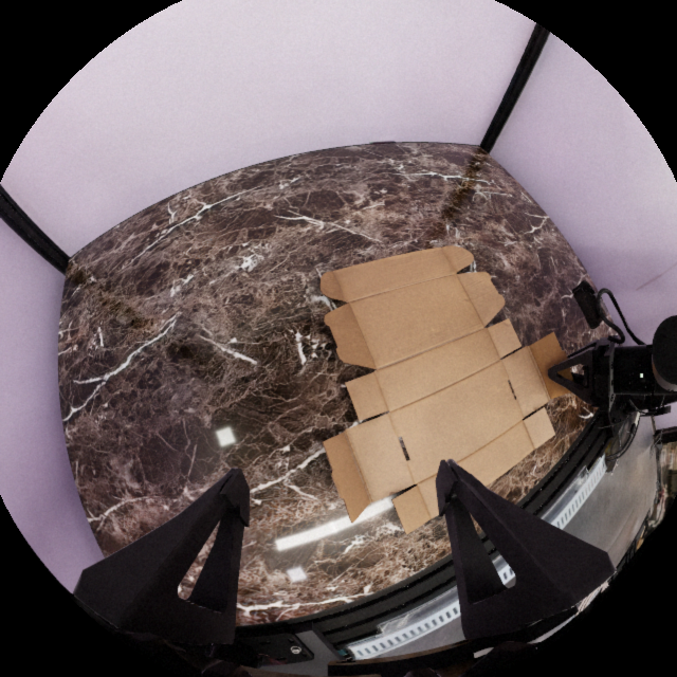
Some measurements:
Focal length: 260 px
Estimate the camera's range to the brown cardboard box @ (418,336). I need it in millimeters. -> Roughly 305 millimeters
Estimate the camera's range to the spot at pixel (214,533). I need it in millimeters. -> Roughly 212 millimeters
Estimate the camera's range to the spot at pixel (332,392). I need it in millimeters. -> Roughly 279 millimeters
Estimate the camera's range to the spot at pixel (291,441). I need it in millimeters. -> Roughly 259 millimeters
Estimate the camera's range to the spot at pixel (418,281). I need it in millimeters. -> Roughly 333 millimeters
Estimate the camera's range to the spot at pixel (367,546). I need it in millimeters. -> Roughly 222 millimeters
